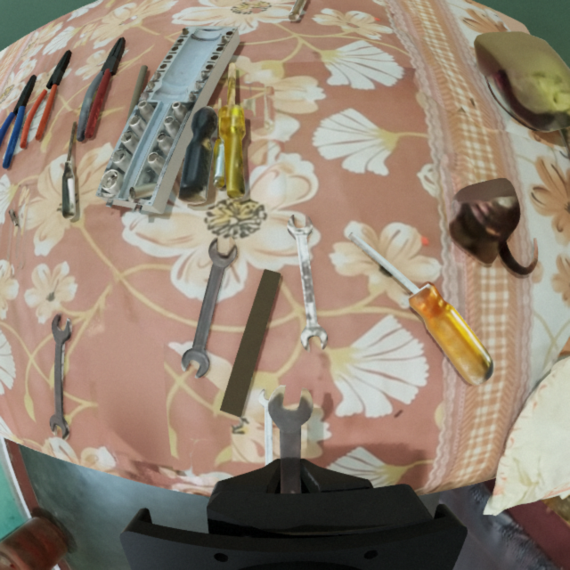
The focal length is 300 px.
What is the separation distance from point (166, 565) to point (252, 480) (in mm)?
47

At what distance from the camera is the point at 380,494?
78 millimetres

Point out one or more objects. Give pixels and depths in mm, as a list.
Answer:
- gray wrench [61,420]: 203 mm
- black thick screwdriver [201,164]: 202 mm
- olive green container [508,58]: 182 mm

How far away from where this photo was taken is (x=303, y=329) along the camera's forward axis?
0.211 meters

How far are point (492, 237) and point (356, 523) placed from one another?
223mm

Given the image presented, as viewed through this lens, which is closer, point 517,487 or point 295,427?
point 295,427

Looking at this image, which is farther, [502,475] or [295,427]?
[502,475]

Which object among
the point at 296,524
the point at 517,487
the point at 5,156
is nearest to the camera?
the point at 296,524

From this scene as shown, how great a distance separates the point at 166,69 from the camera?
0.688 ft

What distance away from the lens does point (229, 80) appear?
218 millimetres

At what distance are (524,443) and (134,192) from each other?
1.296ft

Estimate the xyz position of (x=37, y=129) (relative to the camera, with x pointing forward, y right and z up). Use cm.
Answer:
(22.2, -28.4, 17.9)

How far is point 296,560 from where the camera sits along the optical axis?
0.176 feet

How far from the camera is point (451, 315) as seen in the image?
186 millimetres

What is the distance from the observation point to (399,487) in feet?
0.259

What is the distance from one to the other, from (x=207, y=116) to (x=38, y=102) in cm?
26.8

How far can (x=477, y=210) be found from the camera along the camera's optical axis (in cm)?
19.4

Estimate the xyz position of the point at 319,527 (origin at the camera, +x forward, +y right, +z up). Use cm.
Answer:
(6.6, 1.0, -7.1)
